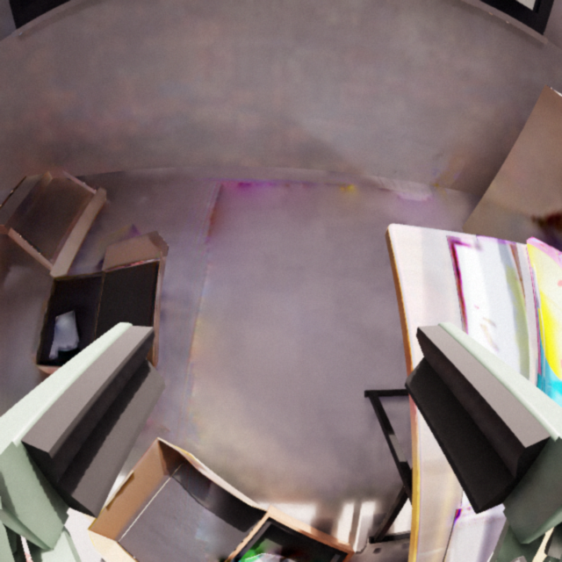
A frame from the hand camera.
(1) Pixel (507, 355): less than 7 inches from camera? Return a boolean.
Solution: False
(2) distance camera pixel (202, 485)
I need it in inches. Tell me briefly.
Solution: 21.9 inches or so.
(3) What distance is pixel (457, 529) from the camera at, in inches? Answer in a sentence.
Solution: I'd say 7.5 inches.
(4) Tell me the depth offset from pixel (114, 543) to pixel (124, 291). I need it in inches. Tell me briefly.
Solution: Looks like 13.8 inches.
